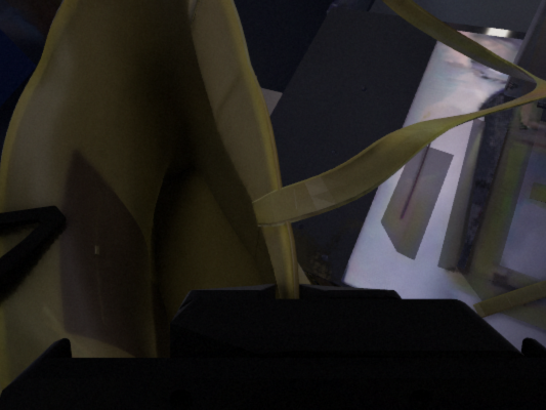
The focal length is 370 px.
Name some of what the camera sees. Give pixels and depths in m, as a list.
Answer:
- pale yellow strip [537, 293]: 0.397 m
- tote handle strap [324, 193]: 0.150 m

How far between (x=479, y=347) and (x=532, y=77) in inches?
10.08

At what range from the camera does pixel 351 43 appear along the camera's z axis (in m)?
0.617

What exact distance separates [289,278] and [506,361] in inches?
3.49

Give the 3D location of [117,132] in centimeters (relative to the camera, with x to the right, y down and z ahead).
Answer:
(-13.7, -6.4, 32.6)

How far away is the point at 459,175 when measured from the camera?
0.478m

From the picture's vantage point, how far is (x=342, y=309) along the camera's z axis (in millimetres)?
84

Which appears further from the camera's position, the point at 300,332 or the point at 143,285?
the point at 143,285

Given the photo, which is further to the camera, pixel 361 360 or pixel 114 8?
pixel 114 8

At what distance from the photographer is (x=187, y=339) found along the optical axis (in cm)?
7.9

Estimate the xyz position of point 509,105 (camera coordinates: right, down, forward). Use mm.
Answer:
(117, -49, 181)

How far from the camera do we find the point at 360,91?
57.2 cm

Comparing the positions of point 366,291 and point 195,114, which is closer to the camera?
point 366,291

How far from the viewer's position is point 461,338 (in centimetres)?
7.1

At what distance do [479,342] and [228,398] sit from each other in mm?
47

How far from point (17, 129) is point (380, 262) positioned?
394 mm

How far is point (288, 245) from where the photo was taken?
15.0 cm

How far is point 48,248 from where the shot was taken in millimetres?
266
